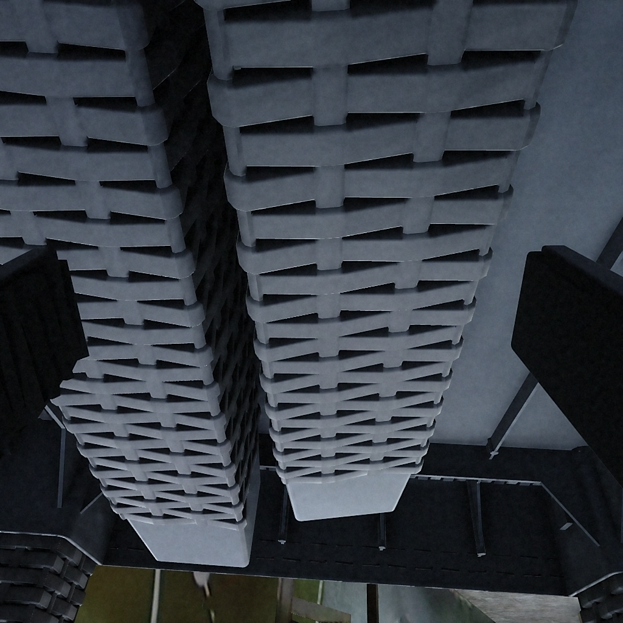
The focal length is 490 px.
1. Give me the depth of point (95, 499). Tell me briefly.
About 30.5 cm.
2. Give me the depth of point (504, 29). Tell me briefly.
About 7.5 cm.
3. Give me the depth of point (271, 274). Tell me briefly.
About 11.3 cm.
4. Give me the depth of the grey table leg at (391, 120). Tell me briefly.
About 8.6 cm.
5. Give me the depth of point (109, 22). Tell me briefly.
About 8.4 cm.
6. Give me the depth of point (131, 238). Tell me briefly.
About 11.7 cm.
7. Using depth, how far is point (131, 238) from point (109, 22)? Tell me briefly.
It's about 4.7 cm.
